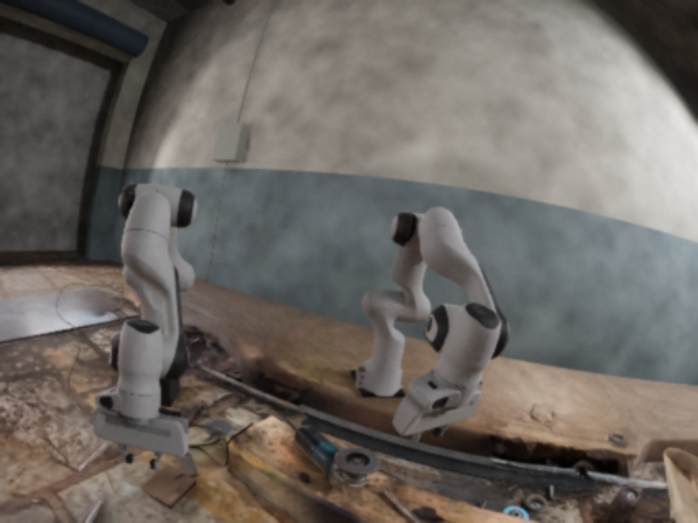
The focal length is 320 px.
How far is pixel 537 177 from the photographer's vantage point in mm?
1660

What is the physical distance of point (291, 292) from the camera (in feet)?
7.426

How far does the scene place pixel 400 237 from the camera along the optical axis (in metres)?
0.897

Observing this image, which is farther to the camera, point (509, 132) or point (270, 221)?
point (270, 221)

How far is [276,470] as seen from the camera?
2.031 feet

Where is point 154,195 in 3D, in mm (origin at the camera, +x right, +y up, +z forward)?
(-440, 150, 624)

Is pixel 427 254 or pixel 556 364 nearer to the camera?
pixel 427 254

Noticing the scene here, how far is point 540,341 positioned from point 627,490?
120.5 cm

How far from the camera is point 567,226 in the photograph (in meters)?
1.603

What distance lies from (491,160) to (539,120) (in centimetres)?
43.7

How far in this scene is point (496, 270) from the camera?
5.811ft

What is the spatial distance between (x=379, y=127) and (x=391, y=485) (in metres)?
1.985

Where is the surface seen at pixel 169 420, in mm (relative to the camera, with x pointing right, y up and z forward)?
(-332, -294, 479)

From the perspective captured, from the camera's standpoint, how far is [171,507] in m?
0.514

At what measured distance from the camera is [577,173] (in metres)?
1.563

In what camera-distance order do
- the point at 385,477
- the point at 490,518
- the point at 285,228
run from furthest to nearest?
the point at 285,228 > the point at 385,477 > the point at 490,518

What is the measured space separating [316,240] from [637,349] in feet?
7.619
